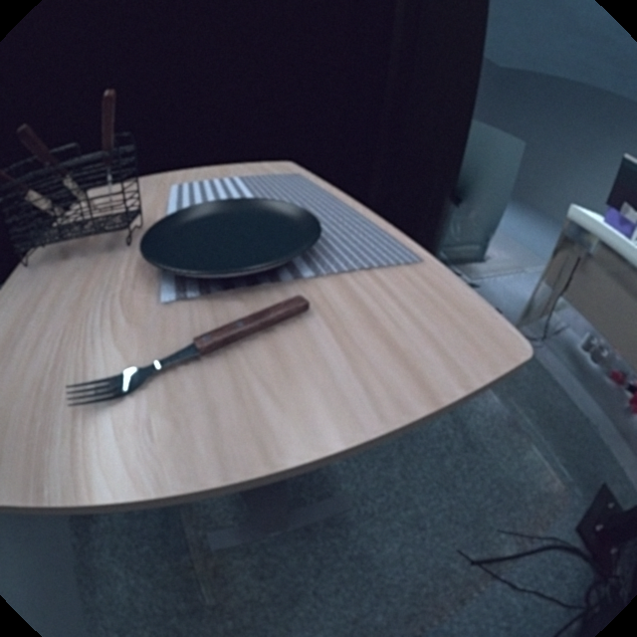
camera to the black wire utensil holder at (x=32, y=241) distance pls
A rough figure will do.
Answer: About 25 cm
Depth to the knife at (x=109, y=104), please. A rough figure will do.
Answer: About 18 cm
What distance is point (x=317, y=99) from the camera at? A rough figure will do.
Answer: About 131 cm
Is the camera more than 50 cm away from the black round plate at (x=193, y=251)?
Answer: Nope
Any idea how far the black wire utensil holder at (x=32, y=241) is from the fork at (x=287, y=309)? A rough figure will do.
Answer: About 37 cm
